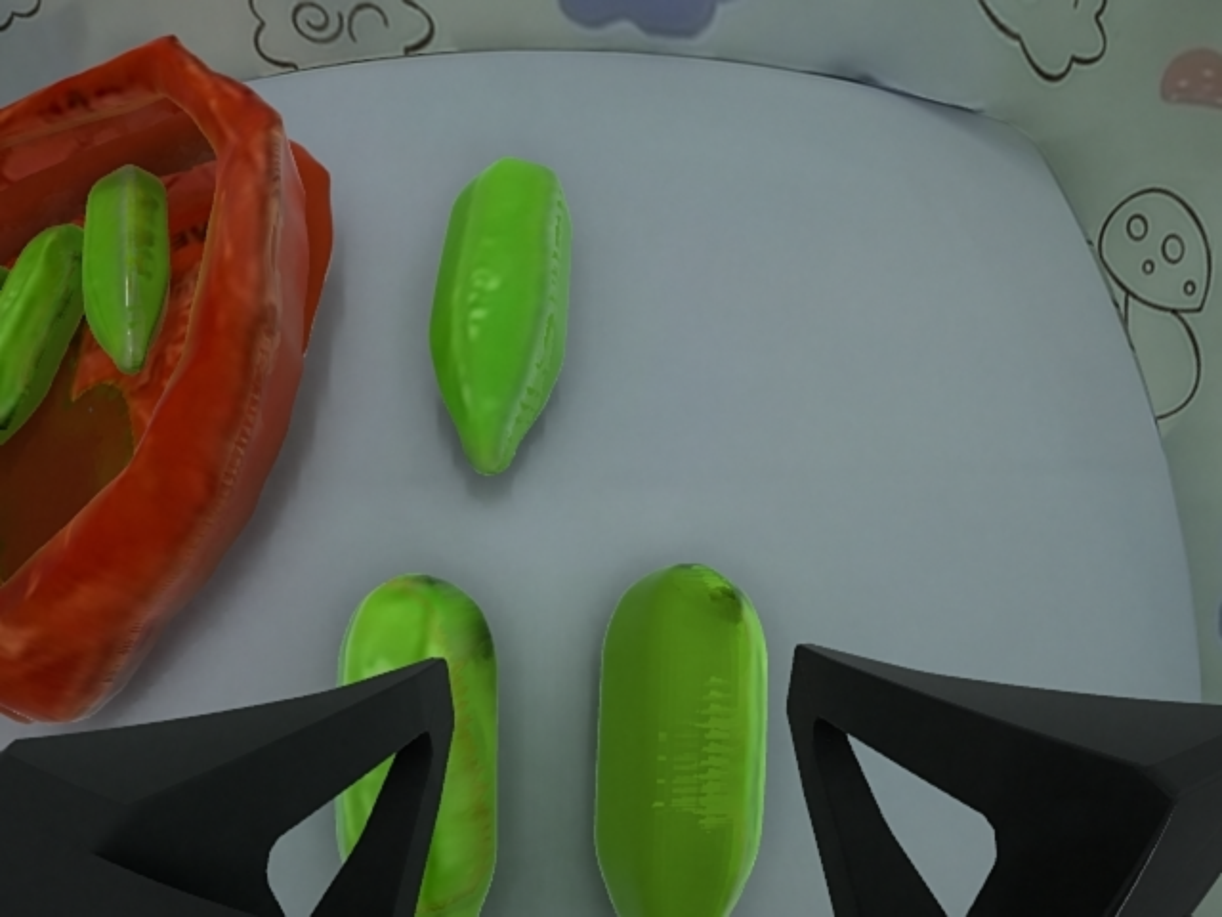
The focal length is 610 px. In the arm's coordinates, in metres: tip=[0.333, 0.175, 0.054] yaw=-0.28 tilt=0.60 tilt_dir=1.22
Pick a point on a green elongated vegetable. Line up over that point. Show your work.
Green elongated vegetable: at (136, 297)
Going straight down, the gripper lands at: (604, 690)
Gap right in the picture ≈ -0.193 m
Gap up in the picture ≈ 0.132 m
Picture right, in the arm's axes = (cos(yaw), sin(yaw)) = (cos(-0.28), sin(-0.28)) = (0.961, -0.276)
Picture up, in the arm's axes = (-sin(yaw), cos(yaw)) = (0.276, 0.961)
Move = gap right * picture right + gap up * picture up = -0.193 * (0.961, -0.276) + 0.132 * (0.276, 0.961) = (-0.149, 0.180) m
New position = tip + move = (0.333, 0.175) + (-0.149, 0.180) = (0.184, 0.355) m
Distance to move = sqrt((-0.149)^2 + 0.180^2) = 0.234 m
Lined up already (within 0.02 m)? 0.234 >= 0.02, so no
